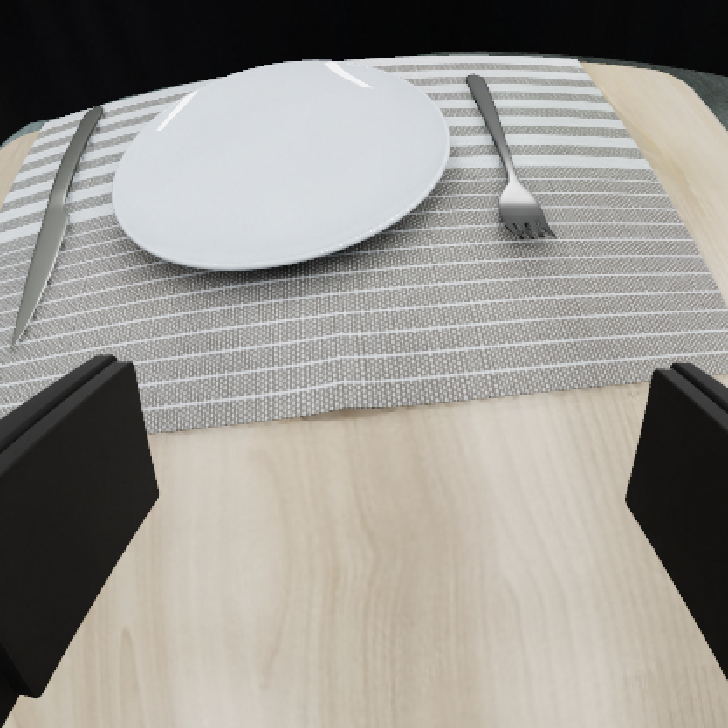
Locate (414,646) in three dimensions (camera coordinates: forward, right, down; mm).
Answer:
(181, 18, 104)

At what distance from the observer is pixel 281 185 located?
0.967ft

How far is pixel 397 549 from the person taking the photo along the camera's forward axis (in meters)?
0.201

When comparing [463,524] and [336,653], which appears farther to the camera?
[463,524]

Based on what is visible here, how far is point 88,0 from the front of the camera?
3.087 ft

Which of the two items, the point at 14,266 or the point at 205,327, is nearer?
the point at 205,327

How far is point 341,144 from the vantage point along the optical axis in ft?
1.023

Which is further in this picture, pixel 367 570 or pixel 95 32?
pixel 95 32

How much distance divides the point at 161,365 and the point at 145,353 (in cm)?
1.3

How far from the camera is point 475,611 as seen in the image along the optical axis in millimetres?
186

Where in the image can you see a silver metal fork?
(517, 201)

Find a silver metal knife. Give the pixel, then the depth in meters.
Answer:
(51,231), 0.304 meters

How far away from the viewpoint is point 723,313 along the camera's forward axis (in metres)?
0.247

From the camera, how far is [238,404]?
236mm

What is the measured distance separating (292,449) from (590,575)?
13.3 cm

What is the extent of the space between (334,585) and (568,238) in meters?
0.212

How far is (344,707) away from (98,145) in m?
0.393

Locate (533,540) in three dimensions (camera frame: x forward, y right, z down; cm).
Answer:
(19.9, 6.6, 6.9)

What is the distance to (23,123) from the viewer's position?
118.8 cm

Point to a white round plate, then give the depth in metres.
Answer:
(306, 138), 0.317 metres
